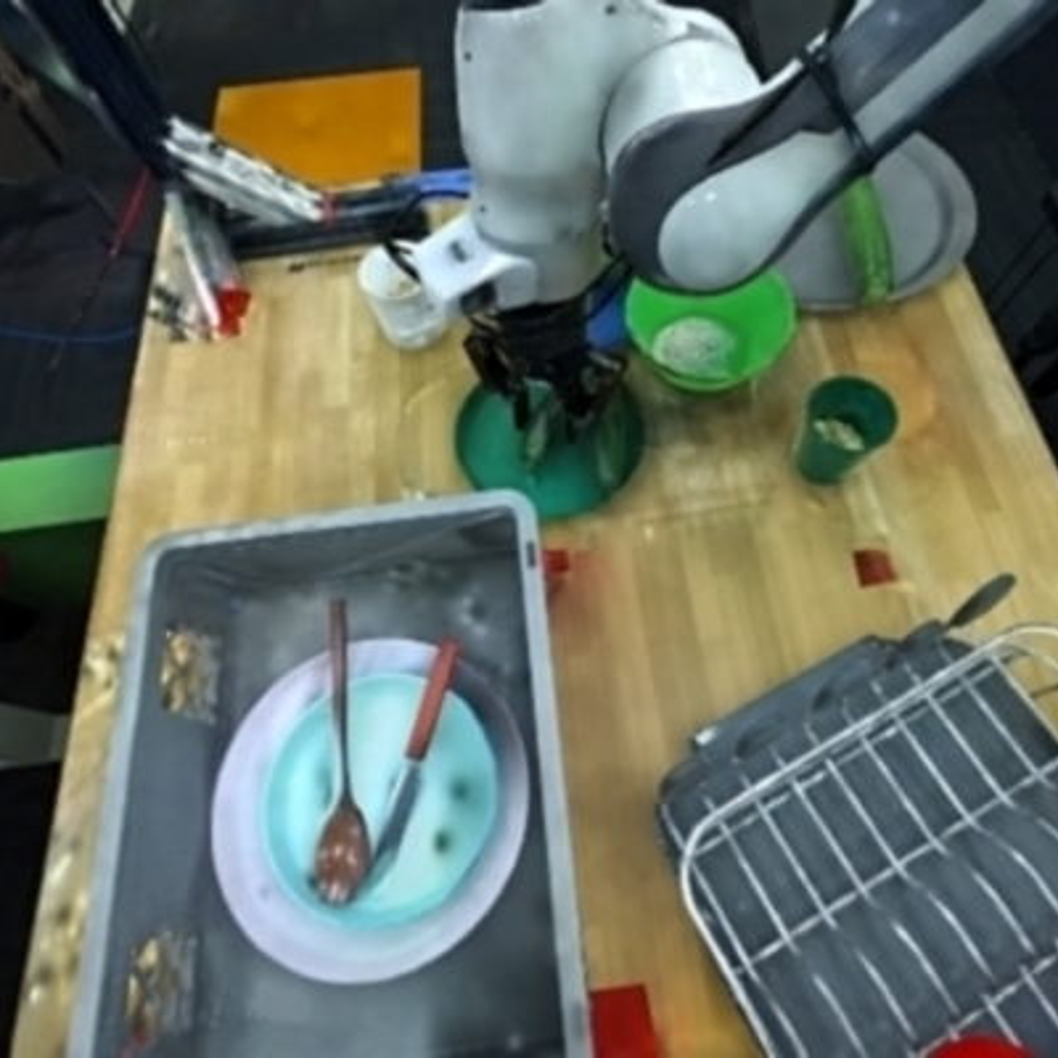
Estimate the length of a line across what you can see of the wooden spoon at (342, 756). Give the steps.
True size ≈ 23.0 cm
Opposite edges: (342, 597), (342, 903)
Size in pixels = 903 - 597 = 306 px
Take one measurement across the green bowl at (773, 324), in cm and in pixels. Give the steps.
True size ≈ 15.1 cm
Opposite edges: (632, 339), (793, 326)
Size in pixels = √((793 - 632)² + (339 - 326)²) = 162 px
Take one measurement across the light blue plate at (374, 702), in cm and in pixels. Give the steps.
True size ≈ 18.0 cm
Opposite edges: (277, 750), (481, 852)
Size in pixels = √((481 - 277)² + (852 - 750)²) = 228 px
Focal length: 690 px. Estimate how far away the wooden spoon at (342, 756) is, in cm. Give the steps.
Depth = focal length × true size / size in pixels = 690 × 23.0 / 306 = 51.9 cm
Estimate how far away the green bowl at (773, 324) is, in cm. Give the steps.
Depth = focal length × true size / size in pixels = 690 × 15.1 / 162 = 64.3 cm
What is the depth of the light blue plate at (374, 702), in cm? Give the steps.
Depth = focal length × true size / size in pixels = 690 × 18.0 / 228 = 54.5 cm
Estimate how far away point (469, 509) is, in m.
0.52
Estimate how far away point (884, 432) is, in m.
0.59
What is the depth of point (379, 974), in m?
0.48
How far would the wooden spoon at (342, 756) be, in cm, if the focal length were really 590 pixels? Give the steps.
Depth = focal length × true size / size in pixels = 590 × 23.0 / 306 = 44.3 cm
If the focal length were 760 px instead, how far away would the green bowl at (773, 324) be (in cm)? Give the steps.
Depth = focal length × true size / size in pixels = 760 × 15.1 / 162 = 70.8 cm
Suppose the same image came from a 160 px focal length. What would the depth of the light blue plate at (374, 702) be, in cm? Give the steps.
Depth = focal length × true size / size in pixels = 160 × 18.0 / 228 = 12.6 cm
